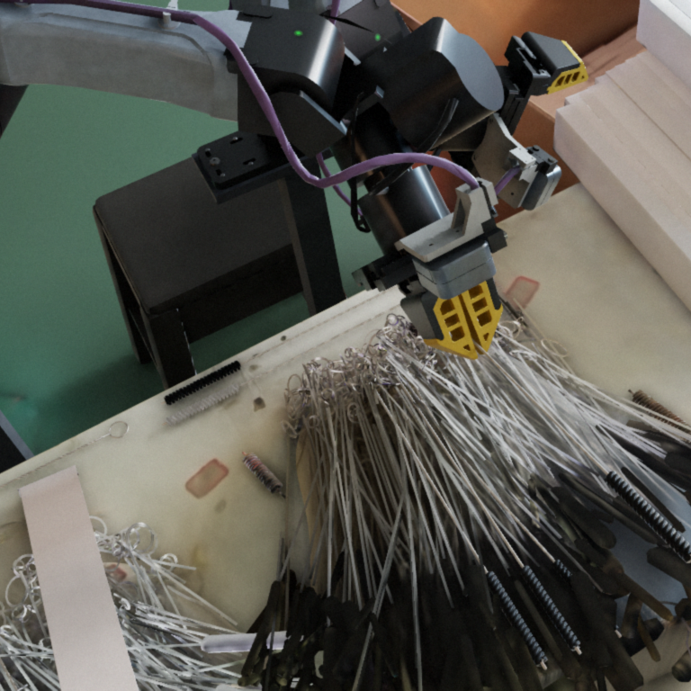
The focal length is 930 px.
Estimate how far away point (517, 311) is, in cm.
82.9
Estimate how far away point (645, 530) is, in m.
0.58
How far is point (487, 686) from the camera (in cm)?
53.1
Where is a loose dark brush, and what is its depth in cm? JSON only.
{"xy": [265, 478], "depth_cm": 77.2}
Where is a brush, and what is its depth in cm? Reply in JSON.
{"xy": [624, 489], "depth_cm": 54.8}
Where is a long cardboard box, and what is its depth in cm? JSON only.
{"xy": [84, 593], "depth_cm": 69.9}
